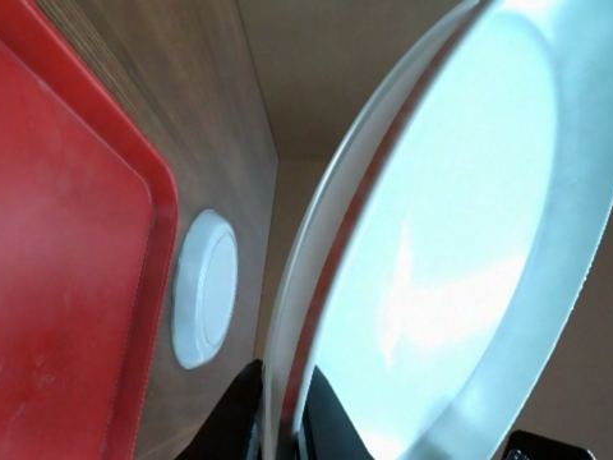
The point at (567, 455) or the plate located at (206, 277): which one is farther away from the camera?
the plate located at (206, 277)
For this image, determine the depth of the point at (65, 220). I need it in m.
0.217 m
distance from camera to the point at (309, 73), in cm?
63.7 cm
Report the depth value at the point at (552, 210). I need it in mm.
190 mm
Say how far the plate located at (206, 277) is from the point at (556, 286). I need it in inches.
11.9 in
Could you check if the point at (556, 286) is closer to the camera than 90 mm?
no
